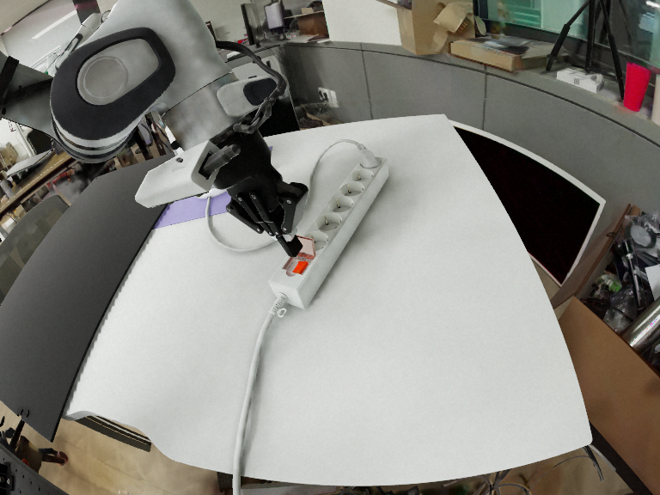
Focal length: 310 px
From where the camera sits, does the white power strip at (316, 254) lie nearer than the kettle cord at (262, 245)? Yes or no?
Yes

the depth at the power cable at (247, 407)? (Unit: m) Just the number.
0.299

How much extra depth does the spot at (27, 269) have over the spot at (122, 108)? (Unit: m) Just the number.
0.454

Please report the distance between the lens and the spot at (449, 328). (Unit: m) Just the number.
0.339

